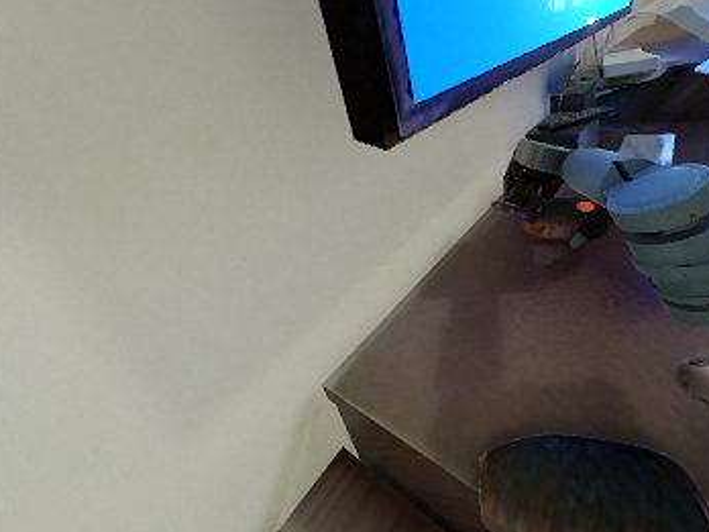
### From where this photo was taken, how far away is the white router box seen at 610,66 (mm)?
730 mm.

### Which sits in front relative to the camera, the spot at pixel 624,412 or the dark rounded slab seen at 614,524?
The dark rounded slab seen at 614,524.

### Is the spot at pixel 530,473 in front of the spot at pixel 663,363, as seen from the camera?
Yes.

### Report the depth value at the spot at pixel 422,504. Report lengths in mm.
400 mm.

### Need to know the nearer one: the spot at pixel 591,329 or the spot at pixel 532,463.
The spot at pixel 532,463.

